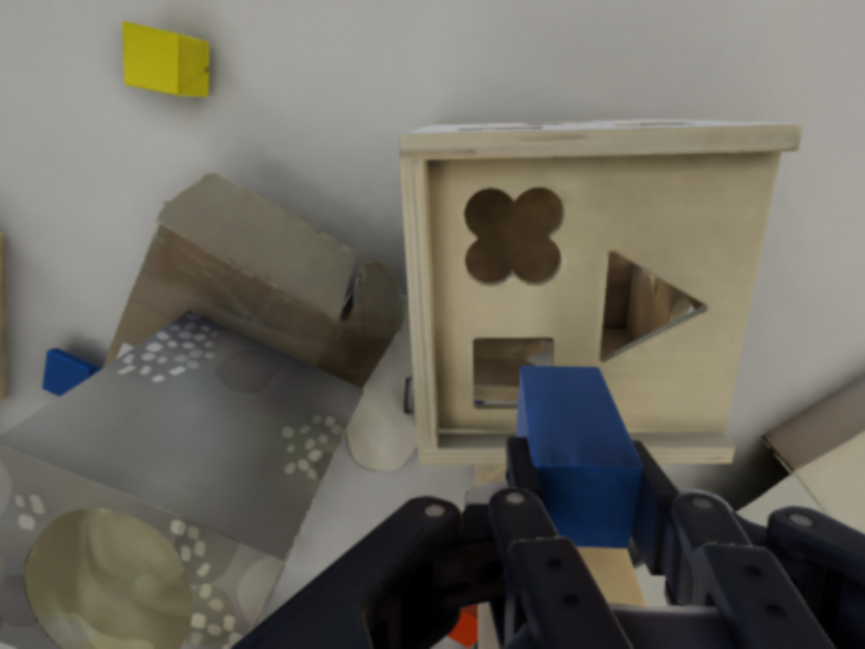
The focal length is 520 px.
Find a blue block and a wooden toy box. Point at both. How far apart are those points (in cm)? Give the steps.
Blue block: at (566, 404), depth: about 16.8 cm
Wooden toy box: at (601, 268), depth: about 20.7 cm
Difference in the image plane: about 5.3 cm
Depth difference = 20.7 - 16.8 = 3.9 cm
Distance = sqrt(difference in the image plane^2 + depth difference^2) = sqrt(5.3^2 + 3.9^2) = 6.6 cm
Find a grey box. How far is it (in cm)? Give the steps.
Pixel: (168, 485)
Opposite edges: (1, 435), (285, 563)
Size in the image = sqrt((285 - 1)^2 + (563 - 435)^2) = 312 px
True size: about 11.1 cm
Distance = focal length * true size / size in the image = 520 * 11.1 / 312 = 18.5 cm
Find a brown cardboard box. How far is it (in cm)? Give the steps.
Pixel: (244, 242)
Opposite edges: (142, 264), (385, 350)
Size in the image = sqrt((385 - 142)^2 + (350 - 264)^2) = 258 px
True size: about 14.6 cm
Distance = focal length * true size / size in the image = 520 * 14.6 / 258 = 29.4 cm
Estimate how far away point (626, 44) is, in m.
0.292
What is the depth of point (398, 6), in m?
0.287
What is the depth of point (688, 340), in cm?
21.8
